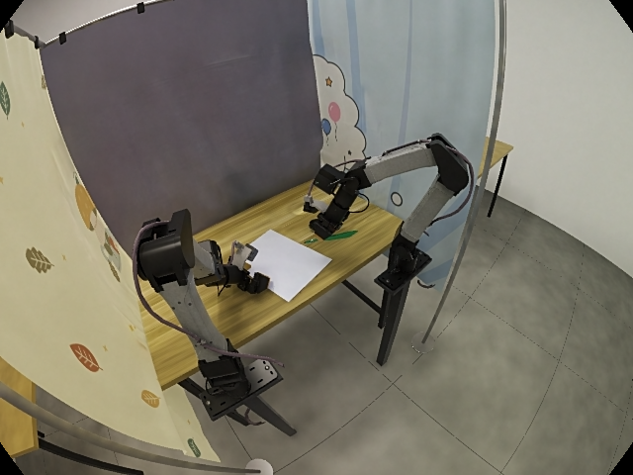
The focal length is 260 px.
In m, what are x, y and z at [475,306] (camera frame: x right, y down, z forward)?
(1.037, 0.449, 1.437)

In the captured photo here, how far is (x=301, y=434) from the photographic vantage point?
992mm

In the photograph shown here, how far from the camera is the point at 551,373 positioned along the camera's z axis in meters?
0.94

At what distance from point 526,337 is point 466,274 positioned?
0.65 meters

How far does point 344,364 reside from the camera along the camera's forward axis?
4.190 ft

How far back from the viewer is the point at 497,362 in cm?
111.3

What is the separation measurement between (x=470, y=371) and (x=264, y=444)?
1.14 metres

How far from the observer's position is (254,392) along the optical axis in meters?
0.53

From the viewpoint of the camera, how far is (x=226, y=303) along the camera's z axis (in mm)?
752

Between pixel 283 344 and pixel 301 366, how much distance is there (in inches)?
6.97

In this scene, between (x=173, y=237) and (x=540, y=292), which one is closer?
(x=173, y=237)

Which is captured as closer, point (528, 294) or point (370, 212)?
point (370, 212)

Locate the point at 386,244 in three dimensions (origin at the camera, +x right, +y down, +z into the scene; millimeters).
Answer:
(246, 26, 893)

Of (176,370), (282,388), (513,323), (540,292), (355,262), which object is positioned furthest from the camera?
(540,292)

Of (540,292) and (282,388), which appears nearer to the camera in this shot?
(282,388)

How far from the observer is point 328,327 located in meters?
1.48

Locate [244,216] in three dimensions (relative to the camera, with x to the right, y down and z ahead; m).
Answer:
(-0.318, -0.094, 1.120)

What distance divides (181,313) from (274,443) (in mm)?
1029

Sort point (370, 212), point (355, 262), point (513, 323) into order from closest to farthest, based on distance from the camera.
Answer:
point (355, 262)
point (370, 212)
point (513, 323)

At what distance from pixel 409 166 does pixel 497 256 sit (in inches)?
68.03

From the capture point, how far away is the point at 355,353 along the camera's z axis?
132.1 centimetres

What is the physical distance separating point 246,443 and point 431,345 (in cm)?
111.4

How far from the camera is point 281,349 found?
137.9cm
